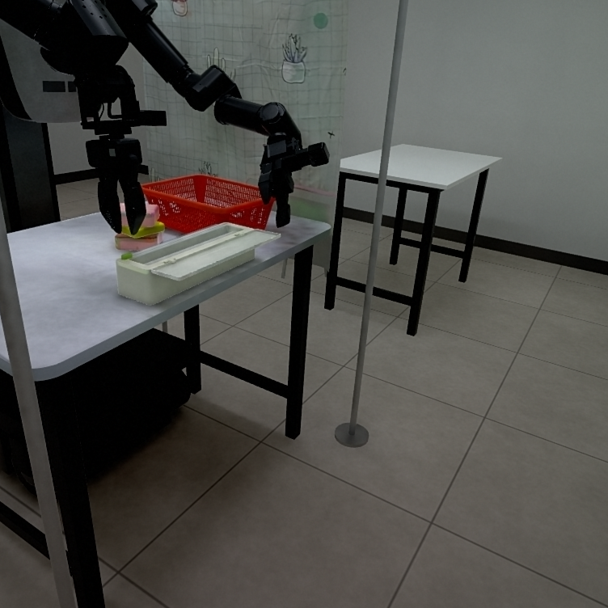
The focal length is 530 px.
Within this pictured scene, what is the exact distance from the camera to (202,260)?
102.0 centimetres

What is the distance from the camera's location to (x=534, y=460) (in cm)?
177.3

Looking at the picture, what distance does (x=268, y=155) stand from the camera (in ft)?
4.449

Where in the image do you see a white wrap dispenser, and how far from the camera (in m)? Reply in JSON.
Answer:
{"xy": [185, 263], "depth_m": 1.000}

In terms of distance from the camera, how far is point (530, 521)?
60.21 inches

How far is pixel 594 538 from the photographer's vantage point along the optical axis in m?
1.486

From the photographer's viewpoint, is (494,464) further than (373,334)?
No

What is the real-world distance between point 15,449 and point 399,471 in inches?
44.24

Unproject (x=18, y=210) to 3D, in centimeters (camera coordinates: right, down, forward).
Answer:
(-79.8, -26.1, 147.2)

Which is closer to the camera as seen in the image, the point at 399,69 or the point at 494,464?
the point at 399,69

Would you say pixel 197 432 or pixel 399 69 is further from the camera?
pixel 197 432

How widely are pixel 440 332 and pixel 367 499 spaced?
3.956 feet

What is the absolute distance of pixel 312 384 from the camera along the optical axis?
6.921ft

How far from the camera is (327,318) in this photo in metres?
2.650

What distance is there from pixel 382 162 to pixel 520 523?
3.623 ft

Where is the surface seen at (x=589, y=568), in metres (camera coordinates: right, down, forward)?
(0.756, 0.703, 1.395)

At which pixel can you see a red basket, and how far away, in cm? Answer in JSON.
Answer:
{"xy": [199, 209], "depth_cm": 129.3}

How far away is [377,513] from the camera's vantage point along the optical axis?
152.4 centimetres

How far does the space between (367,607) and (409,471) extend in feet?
1.653
